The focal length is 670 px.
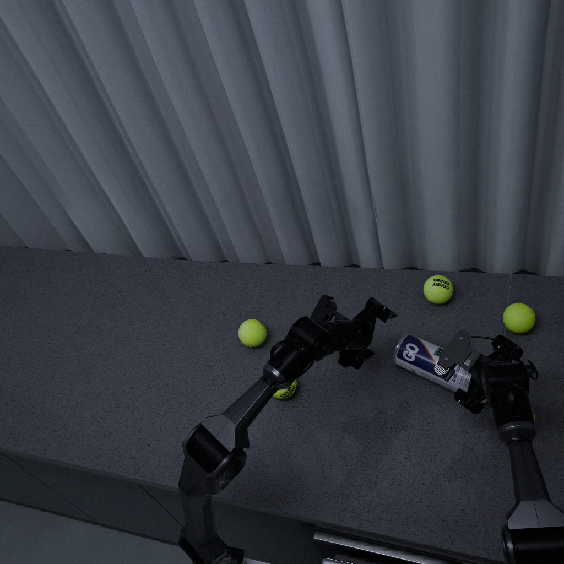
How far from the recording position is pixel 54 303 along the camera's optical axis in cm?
184.1

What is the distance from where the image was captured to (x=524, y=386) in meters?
1.03

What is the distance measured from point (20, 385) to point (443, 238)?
111.2 centimetres

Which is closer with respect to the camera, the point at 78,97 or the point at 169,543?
the point at 78,97

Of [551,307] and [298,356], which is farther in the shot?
[551,307]

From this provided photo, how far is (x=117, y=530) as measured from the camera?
7.579 feet

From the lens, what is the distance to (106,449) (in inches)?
60.16

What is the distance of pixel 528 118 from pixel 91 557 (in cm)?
196.3

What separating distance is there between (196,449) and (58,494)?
1112 millimetres

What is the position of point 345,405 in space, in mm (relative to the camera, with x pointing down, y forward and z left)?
(271, 1464, -139)

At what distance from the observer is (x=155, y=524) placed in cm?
198.3

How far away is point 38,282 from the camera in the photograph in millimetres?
1903

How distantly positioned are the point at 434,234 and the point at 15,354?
3.677ft

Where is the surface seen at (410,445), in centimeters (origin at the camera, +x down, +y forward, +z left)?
(33.8, 137.7, -26.5)

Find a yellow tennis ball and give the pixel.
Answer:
(255, 334)

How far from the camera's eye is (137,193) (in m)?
1.66

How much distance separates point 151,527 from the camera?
2039 mm

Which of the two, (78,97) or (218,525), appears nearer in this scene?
(78,97)
